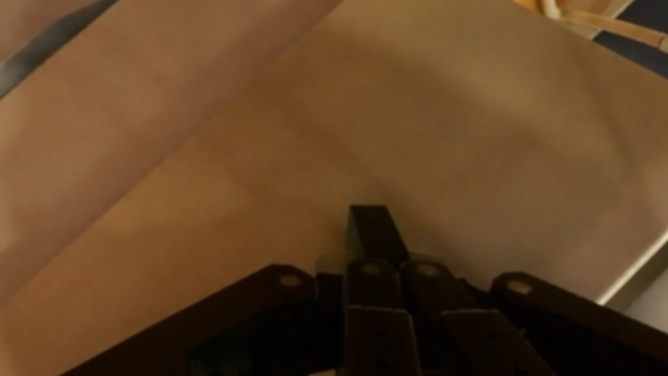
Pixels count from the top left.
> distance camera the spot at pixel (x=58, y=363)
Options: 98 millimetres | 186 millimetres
186 millimetres
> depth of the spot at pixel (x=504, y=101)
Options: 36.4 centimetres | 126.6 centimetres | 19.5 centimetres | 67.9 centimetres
19.5 centimetres
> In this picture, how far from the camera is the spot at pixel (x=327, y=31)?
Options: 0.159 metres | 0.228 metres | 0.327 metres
0.228 metres
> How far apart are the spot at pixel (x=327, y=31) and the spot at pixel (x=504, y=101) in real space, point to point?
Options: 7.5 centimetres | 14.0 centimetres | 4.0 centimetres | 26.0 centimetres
7.5 centimetres
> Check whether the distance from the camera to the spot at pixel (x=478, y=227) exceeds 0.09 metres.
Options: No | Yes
Yes
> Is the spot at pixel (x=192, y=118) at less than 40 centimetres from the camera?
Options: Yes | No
Yes
